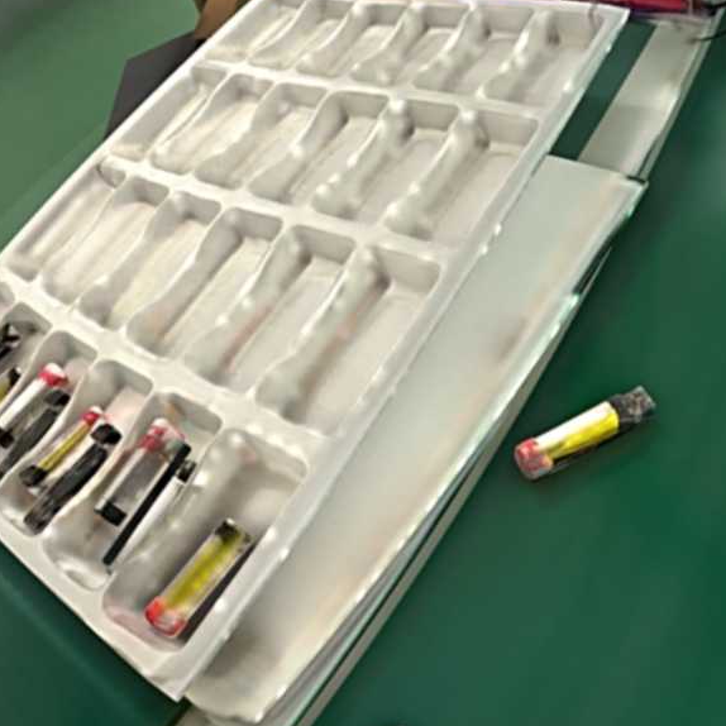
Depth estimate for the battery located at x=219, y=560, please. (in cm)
29.0
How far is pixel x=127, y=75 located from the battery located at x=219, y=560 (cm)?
167.7
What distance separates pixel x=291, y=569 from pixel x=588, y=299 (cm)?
20.5
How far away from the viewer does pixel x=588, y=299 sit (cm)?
37.2
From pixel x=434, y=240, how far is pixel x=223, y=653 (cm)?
22.7
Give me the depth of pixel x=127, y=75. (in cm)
166.0
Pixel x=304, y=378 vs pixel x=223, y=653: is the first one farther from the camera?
Yes
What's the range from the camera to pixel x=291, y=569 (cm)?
30.4
